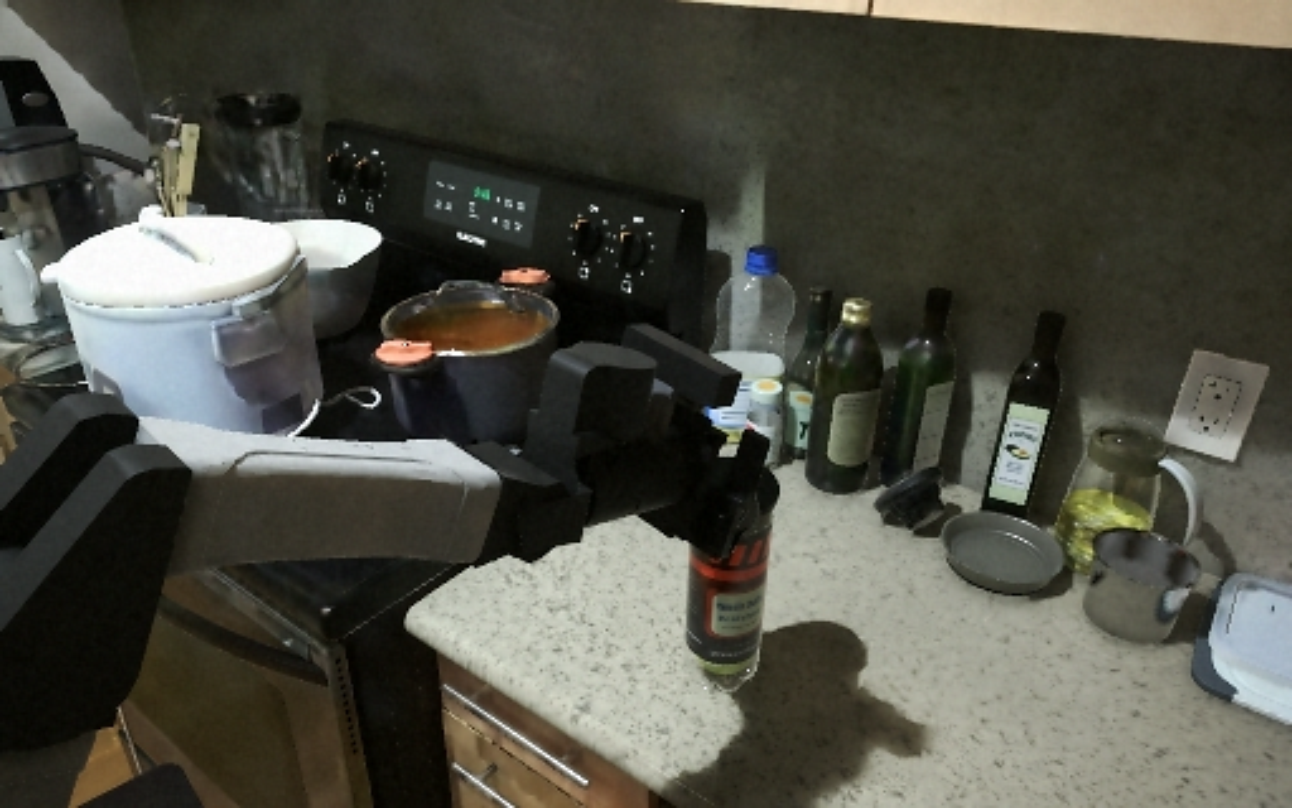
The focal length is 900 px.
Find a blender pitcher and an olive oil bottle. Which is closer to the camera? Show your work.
Blender pitcher: pixel (258, 150), depth: about 156.5 cm
Olive oil bottle: pixel (846, 422), depth: about 111.2 cm
Comparison: 111.2 < 156.5
Answer: olive oil bottle
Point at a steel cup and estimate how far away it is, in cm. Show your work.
Position in the image: (1134, 592)
Edge pixels: (1130, 640), (1152, 533)
Apparent size = sqrt((1152 - 1130)^2 + (640 - 533)^2) = 109 px
Actual size: about 12.0 cm
Distance from the camera = focal length * actual size / apparent size = 900 * 12.0 / 109 = 99.1 cm
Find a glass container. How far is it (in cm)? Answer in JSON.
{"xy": [1116, 465], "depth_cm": 96.5}
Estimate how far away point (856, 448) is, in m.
1.131
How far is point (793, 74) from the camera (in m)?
1.123
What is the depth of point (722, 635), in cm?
82.1
